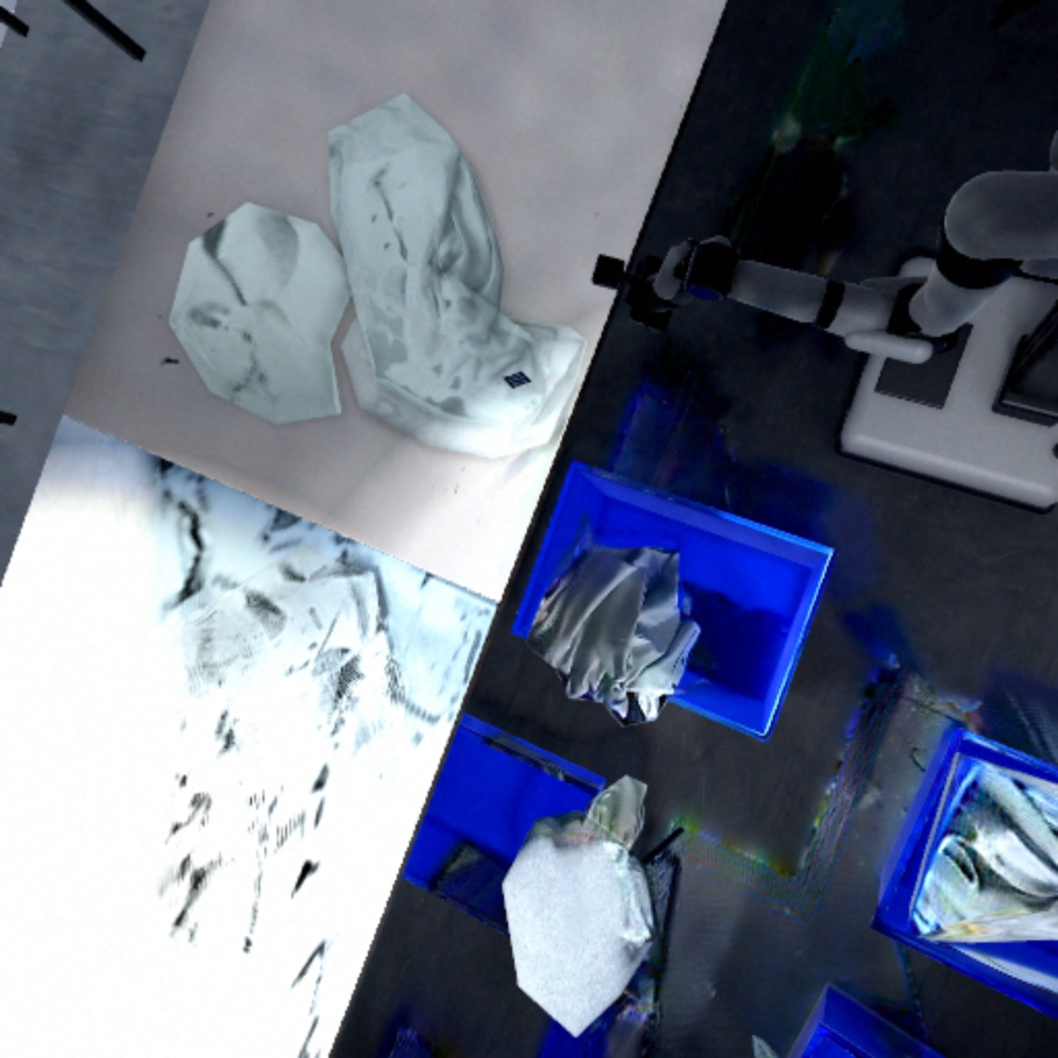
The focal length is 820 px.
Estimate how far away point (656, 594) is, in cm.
196.5
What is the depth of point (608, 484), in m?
2.027
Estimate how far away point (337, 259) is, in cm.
172.3
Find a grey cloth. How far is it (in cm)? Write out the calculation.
Pixel: (627, 664)
Edges: (548, 587), (689, 657)
Size in pixels = sqrt((689 - 548)^2 + (657 - 587)^2) = 157 px
Physical size ≈ 37.6 cm
Depth = focal length * physical size / size in pixels = 820 * 37.6 / 157 = 196.4 cm
